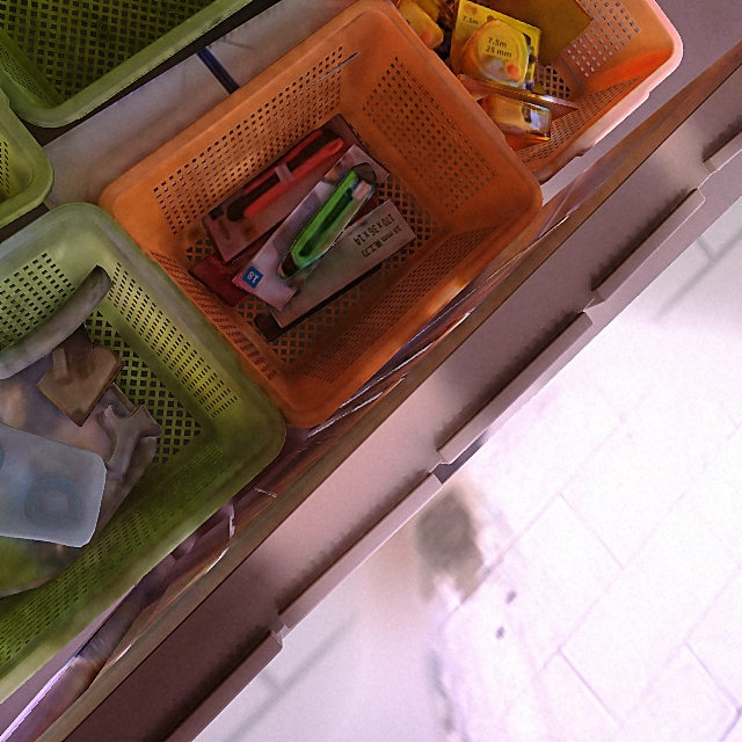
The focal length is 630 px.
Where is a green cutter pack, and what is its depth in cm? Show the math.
Position in the image: (275, 256)
Edge pixels: (255, 296), (372, 156)
Size in pixels = √((372 - 255)² + (296 - 156)²) = 182 px
Real size ≈ 21.8 cm
Distance = focal length · real size / size in pixels = 630 · 21.8 / 182 = 75.5 cm
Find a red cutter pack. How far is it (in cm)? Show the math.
Position in the image: (270, 208)
Edge pixels: (264, 169), (295, 208)
Size in pixels = √((295 - 264)² + (208 - 169)²) = 50 px
Real size ≈ 5.5 cm
Distance = focal length · real size / size in pixels = 630 · 5.5 / 50 = 69.3 cm
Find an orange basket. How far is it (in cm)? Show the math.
Position in the image: (377, 335)
Edge pixels: (202, 314), (466, 88)
Size in pixels = √((466 - 202)² + (314 - 88)²) = 348 px
Real size ≈ 35.9 cm
Distance = focal length · real size / size in pixels = 630 · 35.9 / 348 = 65.0 cm
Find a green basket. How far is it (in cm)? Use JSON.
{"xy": [205, 388], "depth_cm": 62.3}
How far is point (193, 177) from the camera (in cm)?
62.2
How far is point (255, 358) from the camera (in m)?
0.62
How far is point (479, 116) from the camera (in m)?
0.66
